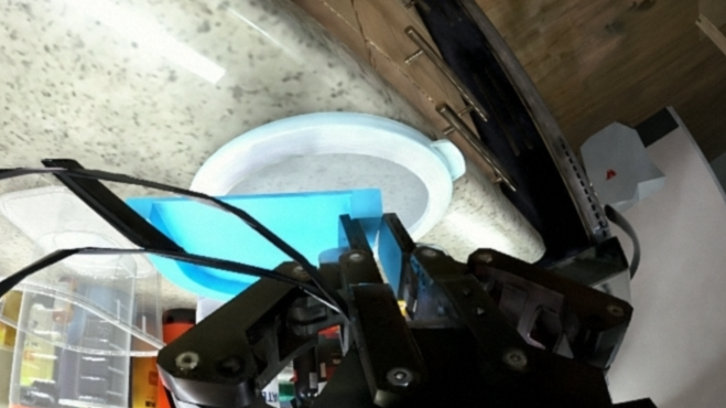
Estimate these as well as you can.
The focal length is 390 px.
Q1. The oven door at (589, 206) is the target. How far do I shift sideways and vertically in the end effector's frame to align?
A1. Right: 35.1cm and down: 8.4cm.

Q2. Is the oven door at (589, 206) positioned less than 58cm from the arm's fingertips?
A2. Yes.

